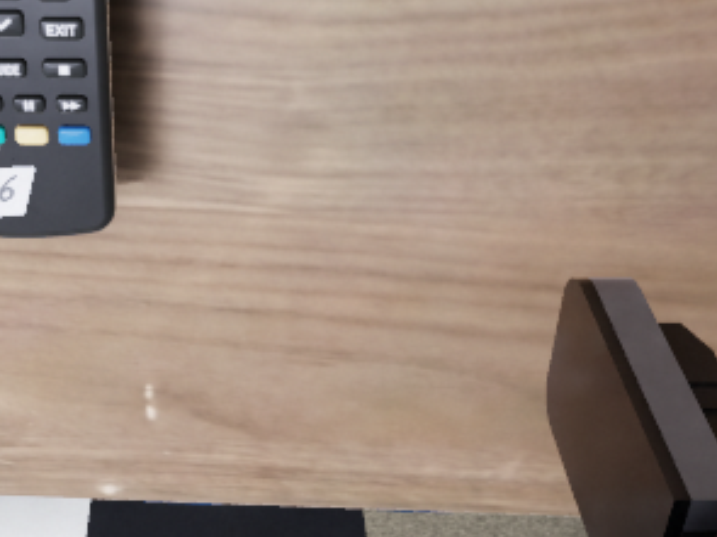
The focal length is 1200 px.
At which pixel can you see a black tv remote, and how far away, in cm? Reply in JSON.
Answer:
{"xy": [25, 49], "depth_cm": 24.8}

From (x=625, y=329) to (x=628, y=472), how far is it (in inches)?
0.64

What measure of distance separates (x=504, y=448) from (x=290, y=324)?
0.077 metres

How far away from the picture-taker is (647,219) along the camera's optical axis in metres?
0.315

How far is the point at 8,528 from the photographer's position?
1.058 metres

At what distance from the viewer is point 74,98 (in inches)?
10.01

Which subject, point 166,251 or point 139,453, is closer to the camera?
point 166,251

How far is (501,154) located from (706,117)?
4.9 centimetres

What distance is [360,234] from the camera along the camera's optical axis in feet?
1.015

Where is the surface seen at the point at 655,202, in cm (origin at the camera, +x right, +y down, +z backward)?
(7.4, -1.7, -31.3)

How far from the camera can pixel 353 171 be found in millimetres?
298

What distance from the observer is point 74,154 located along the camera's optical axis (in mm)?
263

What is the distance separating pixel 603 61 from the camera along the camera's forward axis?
28.8cm

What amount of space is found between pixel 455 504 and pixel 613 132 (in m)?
0.128

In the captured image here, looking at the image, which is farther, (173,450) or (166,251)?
(173,450)

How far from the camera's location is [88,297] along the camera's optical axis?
0.313 meters

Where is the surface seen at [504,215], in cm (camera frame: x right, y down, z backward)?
(3.6, -1.4, -31.0)
